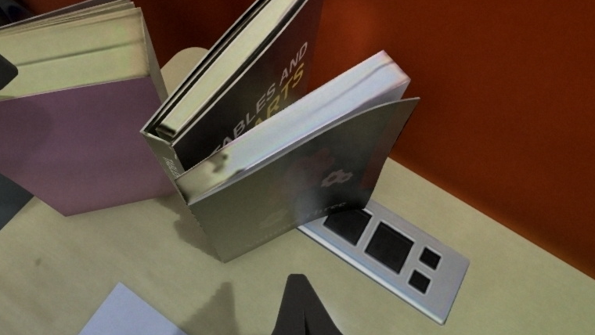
### Not the length, the width: how wide is the silver socket strip @ (373, 234)?
[A] 7.0 centimetres
[B] 10.5 centimetres
[A] 7.0 centimetres

### distance from camera to the black book @ (358, 117)?
[A] 21.0 centimetres
[B] 9.7 centimetres
[A] 21.0 centimetres

### What is the distance between the camera and the silver socket strip @ (373, 234)?
[A] 121.1 centimetres
[B] 37.1 centimetres
[C] 67.0 centimetres
[D] 218.9 centimetres
[B] 37.1 centimetres

